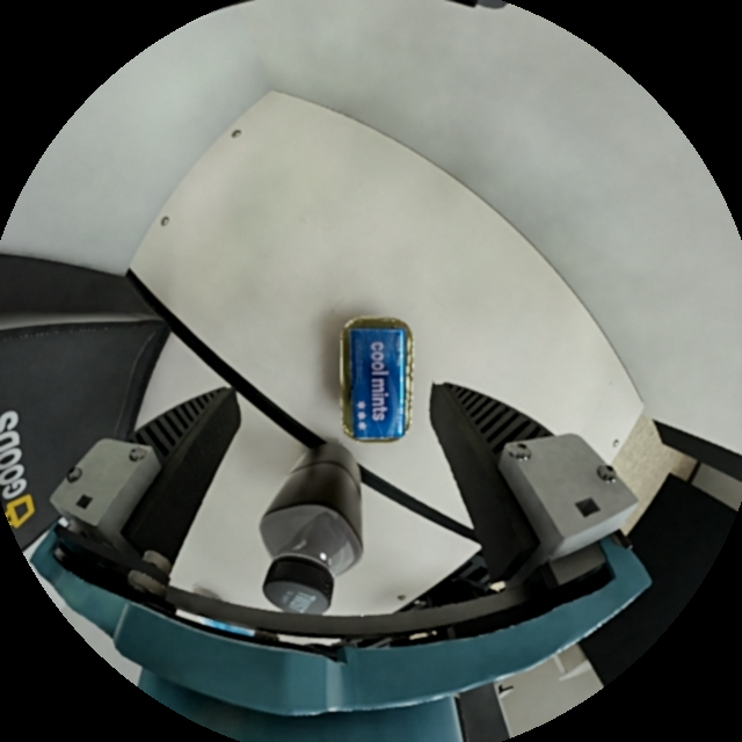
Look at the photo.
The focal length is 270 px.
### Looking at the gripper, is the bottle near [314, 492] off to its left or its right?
left

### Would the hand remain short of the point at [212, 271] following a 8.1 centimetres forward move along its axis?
Yes.

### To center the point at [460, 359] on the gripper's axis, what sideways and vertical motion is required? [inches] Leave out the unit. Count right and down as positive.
(4.5, 1.0)

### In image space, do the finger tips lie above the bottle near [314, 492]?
Yes.

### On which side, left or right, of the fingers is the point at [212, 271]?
left

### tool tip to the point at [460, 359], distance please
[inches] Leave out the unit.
6.6

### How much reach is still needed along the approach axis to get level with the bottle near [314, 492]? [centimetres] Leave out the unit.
0.7

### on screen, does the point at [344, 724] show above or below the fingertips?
Below.

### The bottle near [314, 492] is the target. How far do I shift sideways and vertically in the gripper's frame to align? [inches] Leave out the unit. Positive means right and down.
(-0.7, 2.8)

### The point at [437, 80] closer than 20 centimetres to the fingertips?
No.

